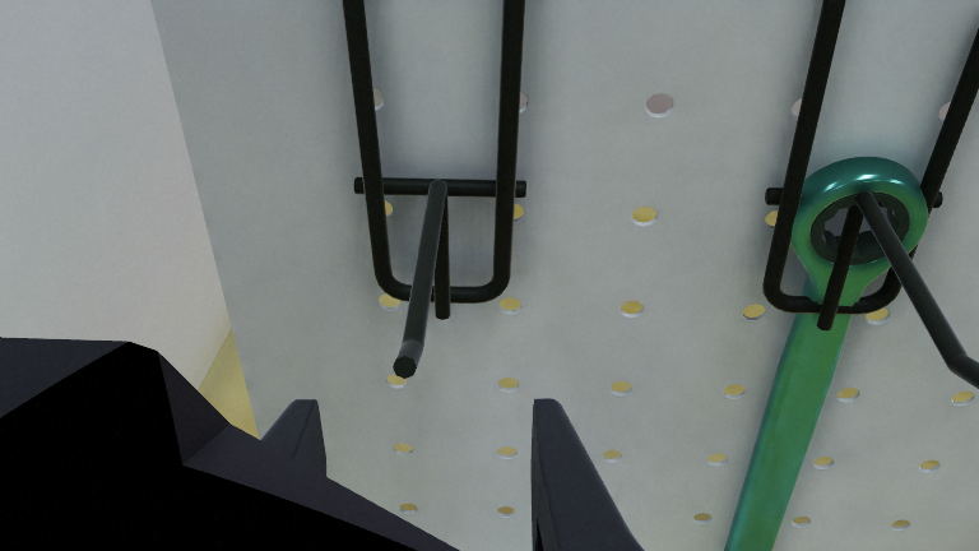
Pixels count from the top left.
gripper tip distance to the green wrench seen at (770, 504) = 15 cm.
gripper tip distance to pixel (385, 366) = 10 cm.
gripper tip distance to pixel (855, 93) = 10 cm.
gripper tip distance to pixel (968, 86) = 11 cm.
